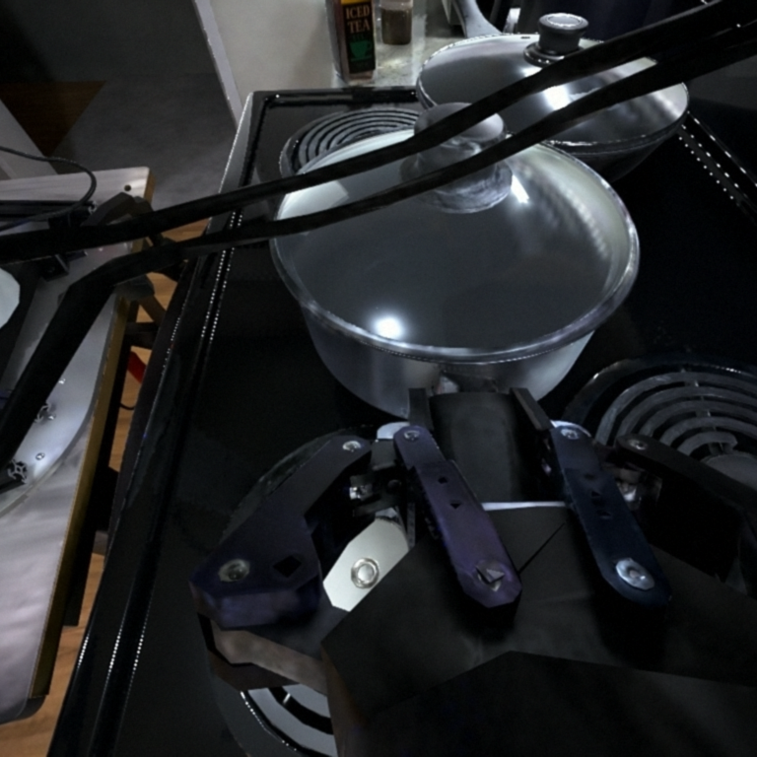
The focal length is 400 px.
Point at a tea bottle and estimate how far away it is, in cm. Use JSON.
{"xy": [346, 48], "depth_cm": 63.6}
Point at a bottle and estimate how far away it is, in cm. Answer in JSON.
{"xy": [395, 16], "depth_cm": 74.2}
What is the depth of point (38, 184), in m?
0.590
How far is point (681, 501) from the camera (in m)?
0.112
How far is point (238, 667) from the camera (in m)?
0.078
